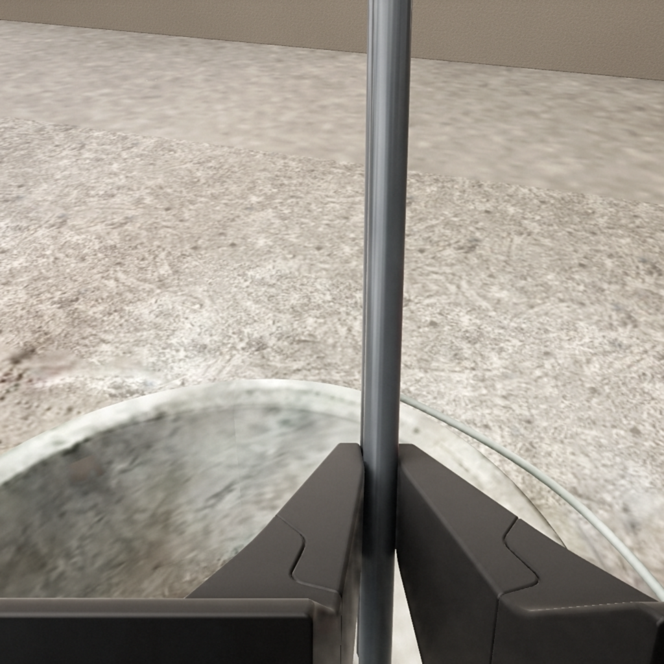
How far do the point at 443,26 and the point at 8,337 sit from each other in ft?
5.02

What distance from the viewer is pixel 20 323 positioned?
0.72m

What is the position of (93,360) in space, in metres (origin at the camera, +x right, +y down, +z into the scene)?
(-0.285, 0.034, 0.672)

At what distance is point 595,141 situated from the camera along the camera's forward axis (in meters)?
1.24

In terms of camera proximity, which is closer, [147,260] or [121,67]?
[147,260]

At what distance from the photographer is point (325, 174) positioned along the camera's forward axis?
3.560 feet

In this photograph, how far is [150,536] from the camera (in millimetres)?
331

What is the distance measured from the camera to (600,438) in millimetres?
594

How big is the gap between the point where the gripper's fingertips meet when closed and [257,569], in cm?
5.1

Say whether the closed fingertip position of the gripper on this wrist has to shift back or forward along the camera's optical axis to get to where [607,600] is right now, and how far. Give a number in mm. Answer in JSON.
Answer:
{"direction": "back", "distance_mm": 54}

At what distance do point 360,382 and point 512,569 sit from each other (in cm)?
58.9

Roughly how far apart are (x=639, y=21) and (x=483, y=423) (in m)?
1.49

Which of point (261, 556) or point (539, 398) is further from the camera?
point (539, 398)

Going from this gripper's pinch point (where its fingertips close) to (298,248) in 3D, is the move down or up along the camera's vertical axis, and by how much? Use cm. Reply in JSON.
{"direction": "up", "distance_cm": 15.6}

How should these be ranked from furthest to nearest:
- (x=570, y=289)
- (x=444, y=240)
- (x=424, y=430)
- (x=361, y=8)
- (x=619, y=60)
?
(x=361, y=8), (x=619, y=60), (x=444, y=240), (x=570, y=289), (x=424, y=430)

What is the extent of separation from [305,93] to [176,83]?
351mm

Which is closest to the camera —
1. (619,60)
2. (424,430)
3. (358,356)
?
(424,430)

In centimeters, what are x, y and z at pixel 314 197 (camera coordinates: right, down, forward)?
(-3.1, -24.1, 100.8)

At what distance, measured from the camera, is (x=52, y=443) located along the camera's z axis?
0.27m

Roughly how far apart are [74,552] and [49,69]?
168.6 centimetres

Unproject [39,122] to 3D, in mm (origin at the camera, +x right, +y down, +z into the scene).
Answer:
(-658, -471, 1270)

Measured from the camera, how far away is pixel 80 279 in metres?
0.80

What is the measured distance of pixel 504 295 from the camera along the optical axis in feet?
2.58

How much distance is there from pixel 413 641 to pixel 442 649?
0.936 feet

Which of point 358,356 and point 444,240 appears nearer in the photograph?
point 358,356

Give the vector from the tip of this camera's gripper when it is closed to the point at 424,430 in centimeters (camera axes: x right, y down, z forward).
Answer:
(3.8, 2.1, 16.6)

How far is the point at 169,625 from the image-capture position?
0.111ft
